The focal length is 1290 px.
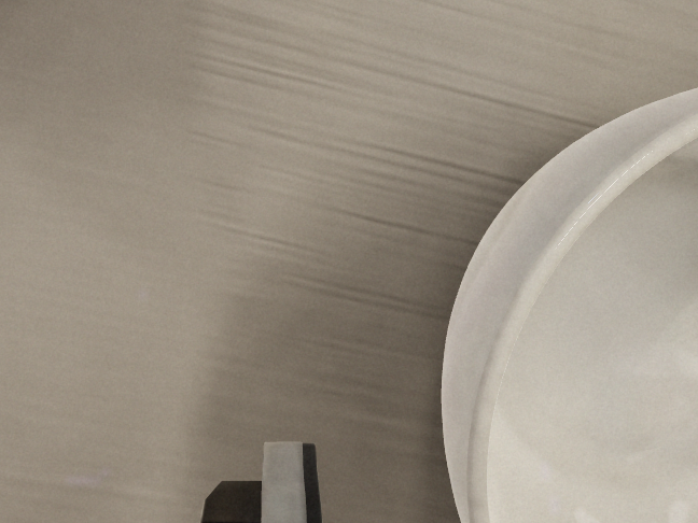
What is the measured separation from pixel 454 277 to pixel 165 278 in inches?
2.59

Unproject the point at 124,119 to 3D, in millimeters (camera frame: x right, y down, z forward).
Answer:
(-47, -30, 266)

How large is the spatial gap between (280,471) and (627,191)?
165 millimetres

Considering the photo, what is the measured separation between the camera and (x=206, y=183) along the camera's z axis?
10.79 inches

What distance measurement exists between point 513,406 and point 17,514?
11.5 centimetres

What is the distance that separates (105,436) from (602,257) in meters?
0.119

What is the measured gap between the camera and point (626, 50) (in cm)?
29.1

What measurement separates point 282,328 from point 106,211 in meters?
0.048

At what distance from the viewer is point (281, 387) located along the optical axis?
29.1 cm

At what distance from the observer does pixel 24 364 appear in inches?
10.80

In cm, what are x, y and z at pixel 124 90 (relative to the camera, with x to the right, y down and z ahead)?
(-4.7, -3.6, 26.4)

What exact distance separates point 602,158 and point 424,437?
0.103 m

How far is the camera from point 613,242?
0.295 metres

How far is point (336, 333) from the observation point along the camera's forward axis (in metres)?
0.291

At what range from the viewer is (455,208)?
29.0cm

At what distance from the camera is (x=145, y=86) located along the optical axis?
0.870ft

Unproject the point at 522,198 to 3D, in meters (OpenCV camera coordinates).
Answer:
(0.032, -0.012, 0.244)

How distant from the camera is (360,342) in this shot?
11.54 inches
